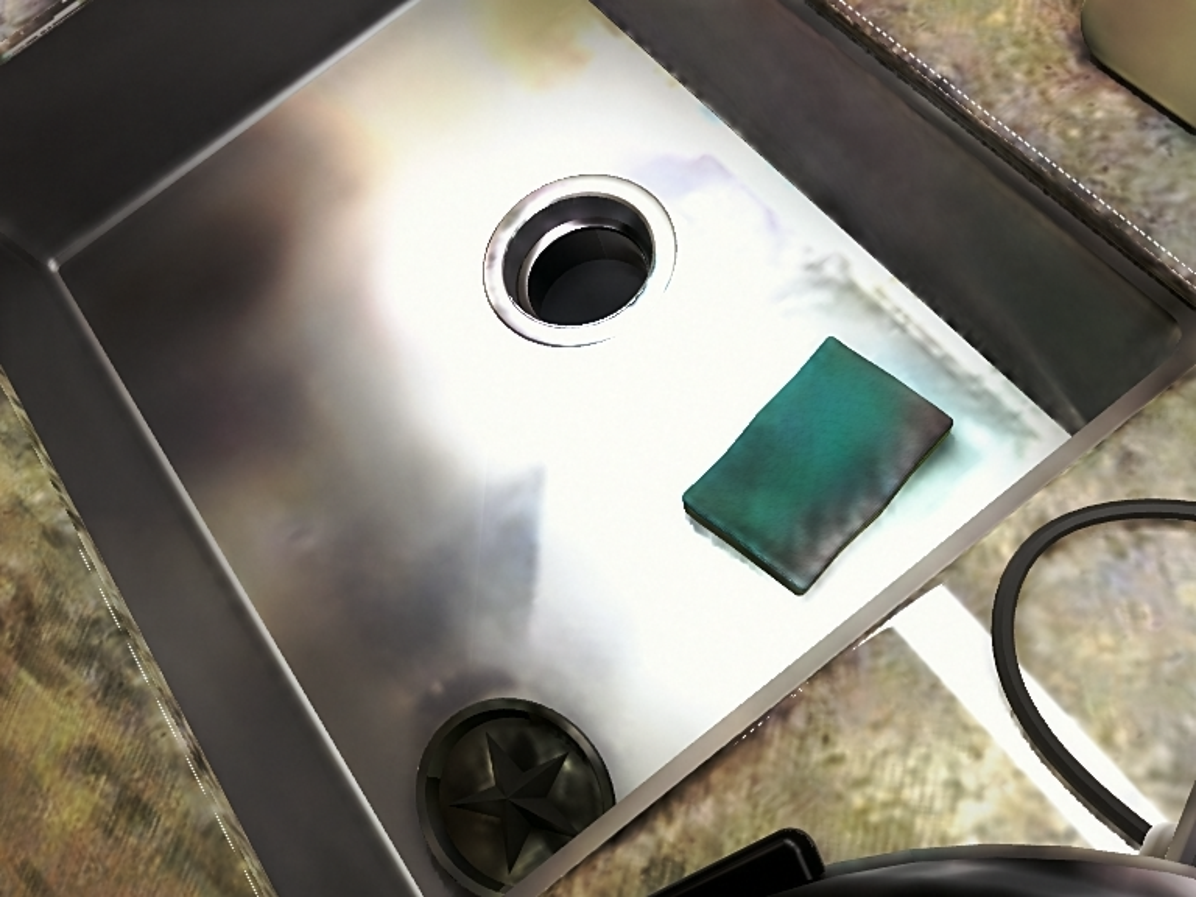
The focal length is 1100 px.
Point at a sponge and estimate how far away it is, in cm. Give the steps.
Location: (858, 410)
Edge pixels: (738, 551), (897, 378)
Apparent size = √((897 − 738)² + (551 − 378)²) = 235 px
Real size ≈ 11.4 cm
Depth = focal length × real size / apparent size = 1100 × 11.4 / 235 = 53.4 cm
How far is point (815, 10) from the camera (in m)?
0.493
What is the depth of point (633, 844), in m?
0.360
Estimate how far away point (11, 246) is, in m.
0.669
